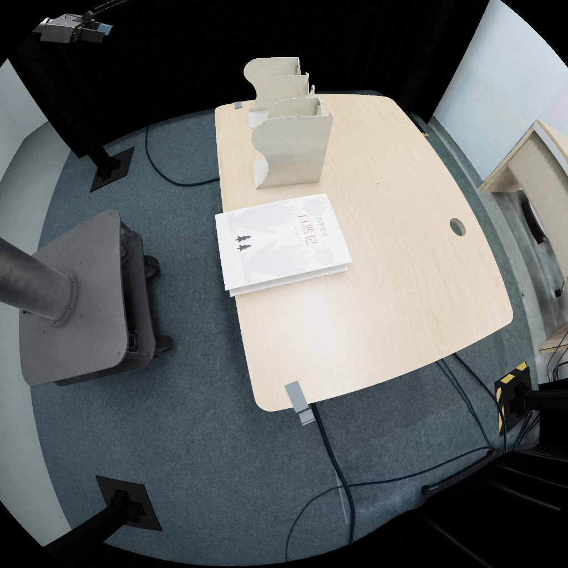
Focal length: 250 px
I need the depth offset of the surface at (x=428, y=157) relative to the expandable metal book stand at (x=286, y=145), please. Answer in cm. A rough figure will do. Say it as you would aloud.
Fifteen centimetres
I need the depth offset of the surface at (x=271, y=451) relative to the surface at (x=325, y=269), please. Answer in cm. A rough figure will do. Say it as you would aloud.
Forty-one centimetres
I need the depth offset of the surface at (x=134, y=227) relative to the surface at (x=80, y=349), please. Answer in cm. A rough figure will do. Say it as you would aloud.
Sixty centimetres
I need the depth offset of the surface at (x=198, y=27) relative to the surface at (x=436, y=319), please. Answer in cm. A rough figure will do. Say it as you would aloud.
Thirty-eight centimetres
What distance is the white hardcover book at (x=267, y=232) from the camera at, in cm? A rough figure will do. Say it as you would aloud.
Forty-one centimetres
